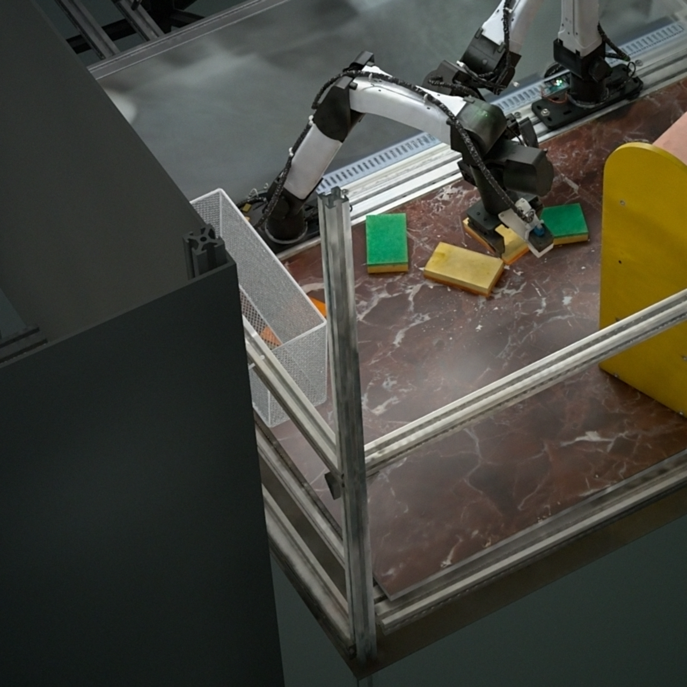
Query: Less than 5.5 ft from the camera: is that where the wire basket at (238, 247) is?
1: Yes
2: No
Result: 2
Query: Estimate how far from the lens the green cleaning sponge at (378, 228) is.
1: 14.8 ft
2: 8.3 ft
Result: 1
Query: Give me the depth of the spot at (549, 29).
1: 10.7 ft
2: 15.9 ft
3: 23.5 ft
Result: 2
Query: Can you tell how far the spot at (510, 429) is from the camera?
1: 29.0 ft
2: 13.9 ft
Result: 2
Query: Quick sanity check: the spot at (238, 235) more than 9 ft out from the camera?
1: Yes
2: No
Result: 1
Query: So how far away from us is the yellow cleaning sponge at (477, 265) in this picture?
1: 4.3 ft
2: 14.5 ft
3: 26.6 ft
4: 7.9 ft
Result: 2
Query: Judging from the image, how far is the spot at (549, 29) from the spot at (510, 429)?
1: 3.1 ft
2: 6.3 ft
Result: 1
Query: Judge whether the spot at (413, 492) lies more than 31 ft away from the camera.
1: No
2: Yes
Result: 1
